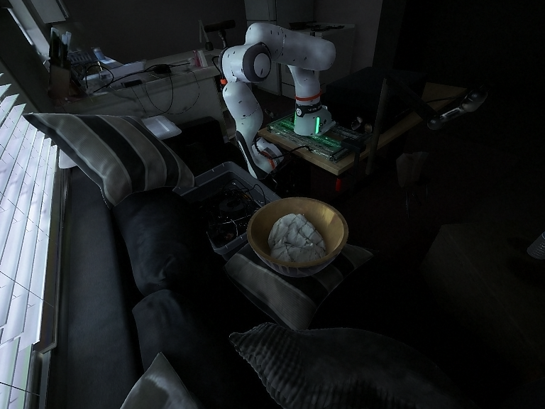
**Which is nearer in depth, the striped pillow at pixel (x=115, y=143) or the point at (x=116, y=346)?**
The point at (x=116, y=346)

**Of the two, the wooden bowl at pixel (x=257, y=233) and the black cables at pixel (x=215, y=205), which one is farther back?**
The black cables

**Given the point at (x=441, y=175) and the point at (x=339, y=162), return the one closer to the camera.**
The point at (x=339, y=162)

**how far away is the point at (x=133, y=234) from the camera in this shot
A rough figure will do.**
0.79 metres

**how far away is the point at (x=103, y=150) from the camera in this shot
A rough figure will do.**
0.85 metres

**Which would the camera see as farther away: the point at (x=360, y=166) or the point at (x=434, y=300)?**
The point at (x=360, y=166)

